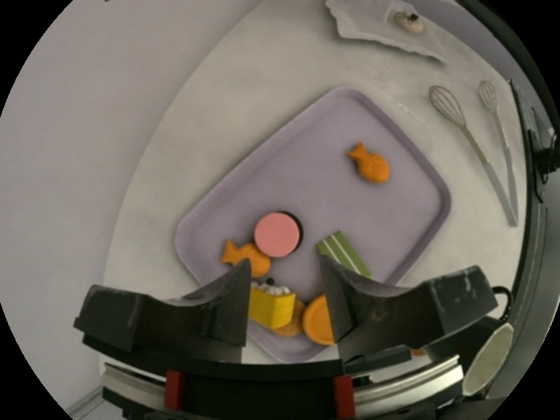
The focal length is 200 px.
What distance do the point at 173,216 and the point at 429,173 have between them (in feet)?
1.100

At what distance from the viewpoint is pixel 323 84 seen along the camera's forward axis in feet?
0.789

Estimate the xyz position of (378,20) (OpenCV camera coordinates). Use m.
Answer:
(0.204, -0.393, 0.252)

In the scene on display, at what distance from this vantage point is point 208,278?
215mm

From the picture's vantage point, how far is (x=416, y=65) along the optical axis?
0.241 m

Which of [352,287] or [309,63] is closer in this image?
[352,287]

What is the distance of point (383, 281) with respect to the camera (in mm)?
209

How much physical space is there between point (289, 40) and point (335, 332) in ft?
1.256

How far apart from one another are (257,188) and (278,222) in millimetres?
51

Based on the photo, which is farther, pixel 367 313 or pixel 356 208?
pixel 356 208

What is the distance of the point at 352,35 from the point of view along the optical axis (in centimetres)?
22.5

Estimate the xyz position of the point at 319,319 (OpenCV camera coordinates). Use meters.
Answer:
(0.041, 0.114, 0.189)

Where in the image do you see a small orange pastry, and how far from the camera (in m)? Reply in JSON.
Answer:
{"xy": [375, 168], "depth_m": 0.207}

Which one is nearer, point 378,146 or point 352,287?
point 352,287

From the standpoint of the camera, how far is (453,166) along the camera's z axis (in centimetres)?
22.1

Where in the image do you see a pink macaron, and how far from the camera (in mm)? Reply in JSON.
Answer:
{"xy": [272, 243], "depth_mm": 197}

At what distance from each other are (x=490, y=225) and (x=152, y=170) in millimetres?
536

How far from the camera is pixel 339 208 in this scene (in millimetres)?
220

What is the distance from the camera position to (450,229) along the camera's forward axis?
213 millimetres
